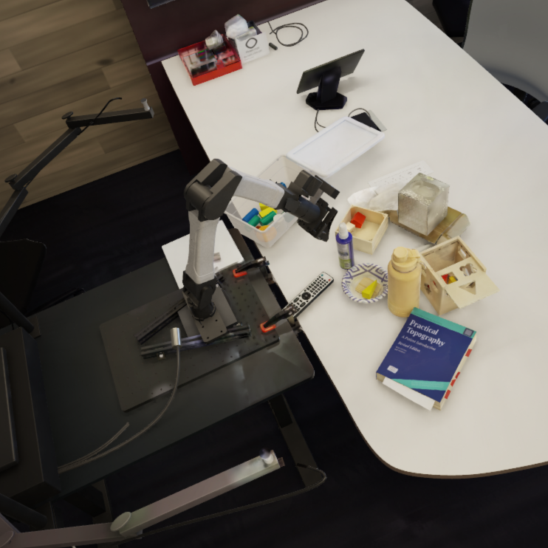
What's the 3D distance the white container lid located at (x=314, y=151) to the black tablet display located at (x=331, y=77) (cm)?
47
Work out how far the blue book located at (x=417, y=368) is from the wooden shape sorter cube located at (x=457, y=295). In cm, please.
23
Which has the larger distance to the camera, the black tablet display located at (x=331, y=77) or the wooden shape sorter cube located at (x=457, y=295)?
black tablet display
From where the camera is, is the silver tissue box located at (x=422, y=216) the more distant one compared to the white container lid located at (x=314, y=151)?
nope
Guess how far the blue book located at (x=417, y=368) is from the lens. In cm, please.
148
